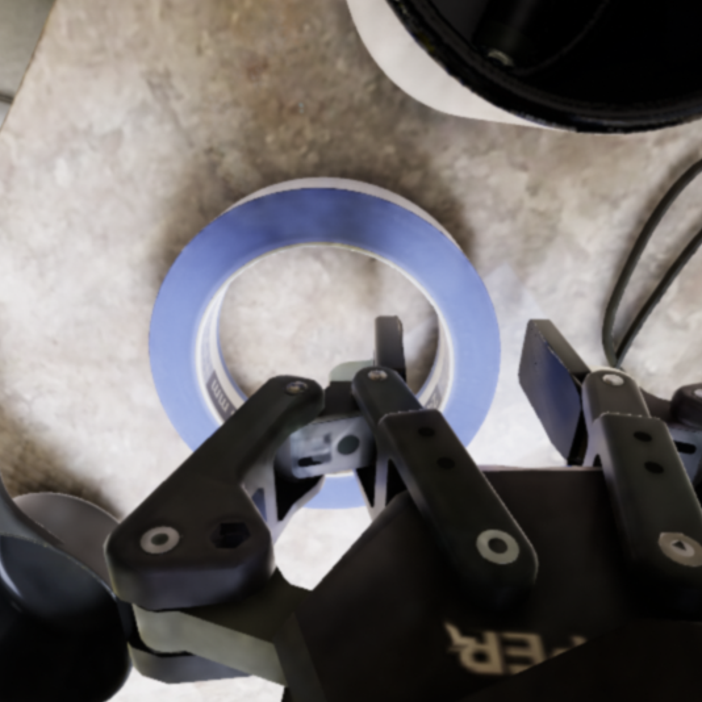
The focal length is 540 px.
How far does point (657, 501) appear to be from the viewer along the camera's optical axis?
81 millimetres

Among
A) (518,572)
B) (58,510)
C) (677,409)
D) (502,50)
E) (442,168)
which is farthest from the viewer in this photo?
(58,510)

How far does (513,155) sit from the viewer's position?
16.7 cm

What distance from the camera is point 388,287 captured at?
184mm

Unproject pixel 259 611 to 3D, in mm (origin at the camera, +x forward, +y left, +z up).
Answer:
(77, 13, -38)

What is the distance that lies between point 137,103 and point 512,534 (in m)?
0.16

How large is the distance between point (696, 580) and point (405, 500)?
44 millimetres

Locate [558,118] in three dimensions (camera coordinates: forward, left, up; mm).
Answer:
(75, -28, 31)

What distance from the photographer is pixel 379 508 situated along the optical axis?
11.0 cm

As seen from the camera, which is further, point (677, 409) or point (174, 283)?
point (174, 283)

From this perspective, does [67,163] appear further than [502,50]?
Yes

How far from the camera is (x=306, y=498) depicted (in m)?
0.12

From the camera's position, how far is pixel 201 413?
0.17 m

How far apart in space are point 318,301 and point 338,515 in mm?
93

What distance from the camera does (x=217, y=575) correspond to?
7.5 centimetres

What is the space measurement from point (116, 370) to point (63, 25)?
0.343ft

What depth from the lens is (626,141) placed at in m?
0.17
